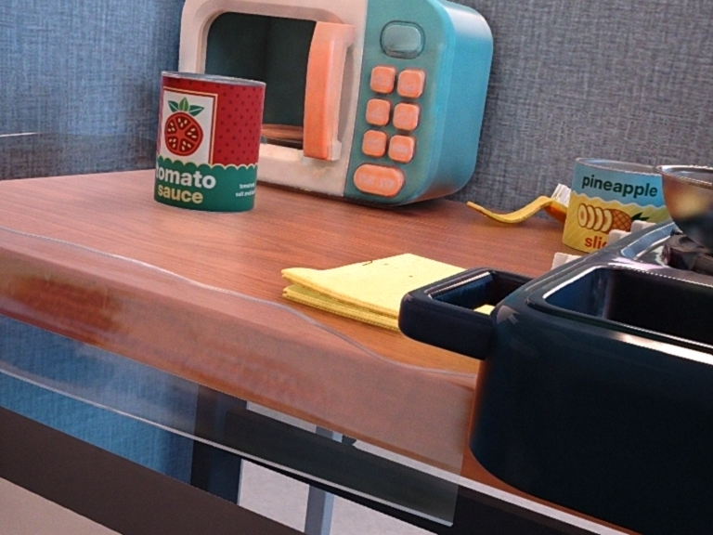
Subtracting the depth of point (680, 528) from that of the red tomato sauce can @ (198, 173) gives 33.7 centimetres.
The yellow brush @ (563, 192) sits 66.5 centimetres from the camera.
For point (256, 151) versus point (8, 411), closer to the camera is point (8, 411).
